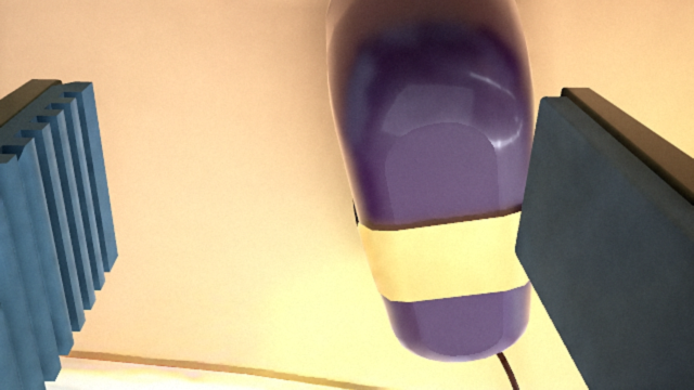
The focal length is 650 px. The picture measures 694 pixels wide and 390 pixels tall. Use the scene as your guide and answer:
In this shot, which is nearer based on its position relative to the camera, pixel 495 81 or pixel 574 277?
pixel 574 277

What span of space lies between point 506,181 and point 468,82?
0.021 m

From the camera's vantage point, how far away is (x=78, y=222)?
0.072m

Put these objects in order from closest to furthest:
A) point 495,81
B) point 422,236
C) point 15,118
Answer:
point 15,118 < point 495,81 < point 422,236

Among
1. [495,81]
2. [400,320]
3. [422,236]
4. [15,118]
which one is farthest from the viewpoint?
[400,320]

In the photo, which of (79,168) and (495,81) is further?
(495,81)

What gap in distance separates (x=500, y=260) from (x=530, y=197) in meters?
0.041

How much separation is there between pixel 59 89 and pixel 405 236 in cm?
6.4

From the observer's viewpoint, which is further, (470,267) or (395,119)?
(470,267)

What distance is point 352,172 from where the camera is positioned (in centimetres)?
10.9

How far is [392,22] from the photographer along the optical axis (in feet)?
0.314

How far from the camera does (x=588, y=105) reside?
73 mm

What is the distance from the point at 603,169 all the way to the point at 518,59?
0.132 feet

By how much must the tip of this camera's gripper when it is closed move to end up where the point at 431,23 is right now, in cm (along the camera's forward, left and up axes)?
(1.1, -1.6, 2.3)

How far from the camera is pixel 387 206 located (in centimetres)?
11.2

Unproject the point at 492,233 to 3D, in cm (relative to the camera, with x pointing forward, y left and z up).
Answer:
(11.5, -2.6, -0.7)

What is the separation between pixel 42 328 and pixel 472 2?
72mm

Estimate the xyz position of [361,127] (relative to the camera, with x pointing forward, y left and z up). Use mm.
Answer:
(100, -2, 11)

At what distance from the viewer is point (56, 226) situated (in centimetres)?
6.6

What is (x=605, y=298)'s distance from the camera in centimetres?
6.2

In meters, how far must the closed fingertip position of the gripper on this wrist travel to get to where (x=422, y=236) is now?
0.039

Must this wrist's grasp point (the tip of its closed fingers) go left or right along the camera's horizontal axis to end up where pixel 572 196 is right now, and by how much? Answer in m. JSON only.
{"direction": "right", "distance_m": 0.028}

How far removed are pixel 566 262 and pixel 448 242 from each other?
0.046 m

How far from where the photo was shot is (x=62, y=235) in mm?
67

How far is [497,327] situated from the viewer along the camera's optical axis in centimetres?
14.1

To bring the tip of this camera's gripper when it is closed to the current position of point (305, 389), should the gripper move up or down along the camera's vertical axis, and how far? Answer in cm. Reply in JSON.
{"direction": "down", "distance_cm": 7.0}

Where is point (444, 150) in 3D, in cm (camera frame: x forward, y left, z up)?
(10.2, -1.5, 0.7)
